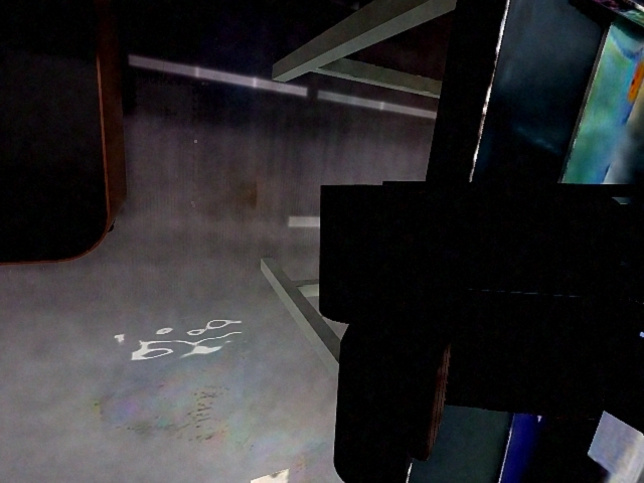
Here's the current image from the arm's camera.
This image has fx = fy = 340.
Determine whether the spot at (12,249) or the spot at (225,259) is closer to the camera. -> spot at (12,249)
What is the Euclidean distance between the spot at (12,249) and the spot at (93,184), in centimeters? Just the number. -> 12.9
Compute the depth of the spot at (93,184) in camera coordinates. Use centimeters. Just the number. -> 45.2
From where this photo was taken, how far away is the spot at (480,308), in centimeters? Just the number. -> 6.6
Tell me how much more distant the spot at (459,13) is than the spot at (522,321). Use centimeters. Just the number. -> 6.3
Camera distance of the spot at (122,63), in centimeters? Just the number. -> 64.0
Estimate how far the spot at (122,63) lies from the spot at (459,13) in the physical scene. Use centimeters. Just the number. -> 71.8
